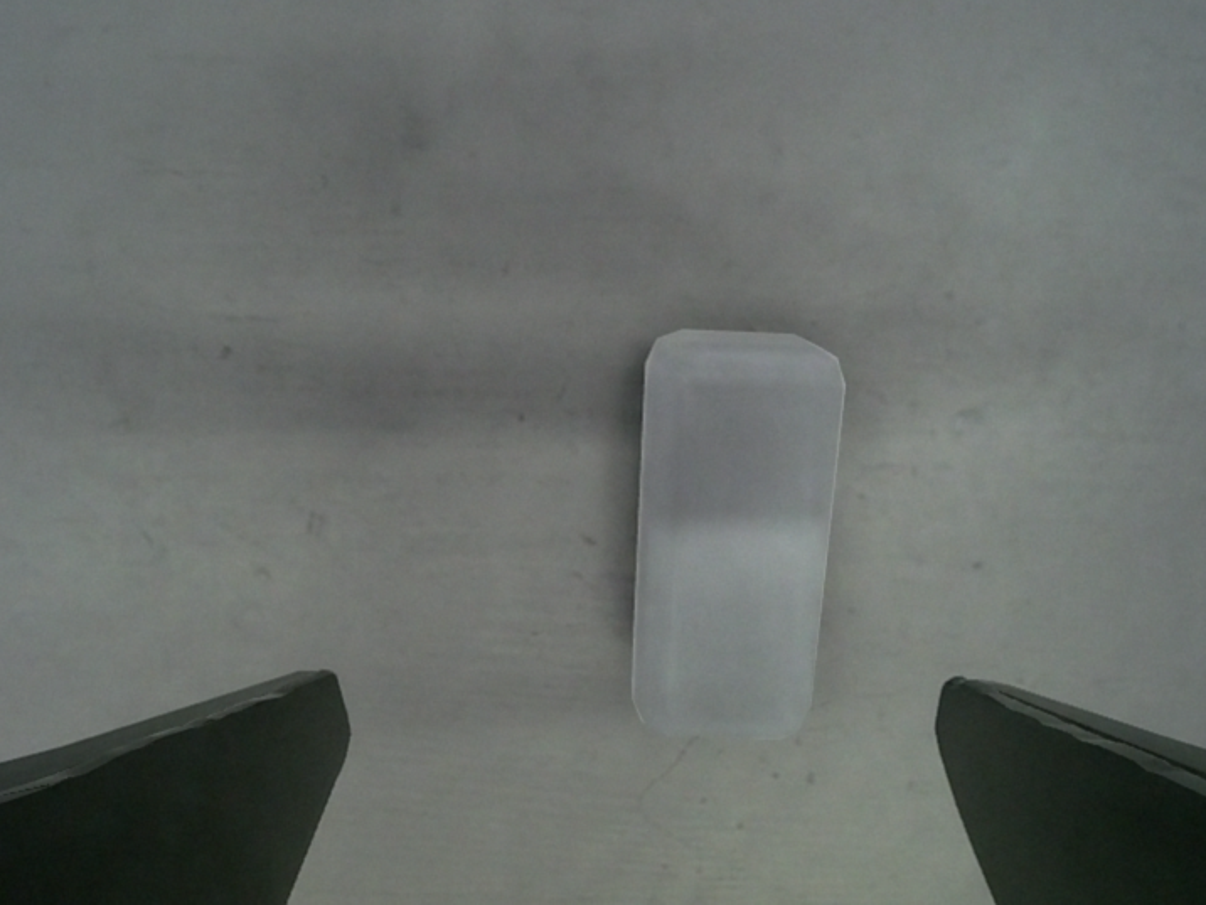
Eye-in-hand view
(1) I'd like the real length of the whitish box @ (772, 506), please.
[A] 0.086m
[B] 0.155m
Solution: A
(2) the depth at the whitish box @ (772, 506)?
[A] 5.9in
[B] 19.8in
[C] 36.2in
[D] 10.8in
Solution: A
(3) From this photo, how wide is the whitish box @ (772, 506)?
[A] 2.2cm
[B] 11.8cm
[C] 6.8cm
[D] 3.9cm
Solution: D
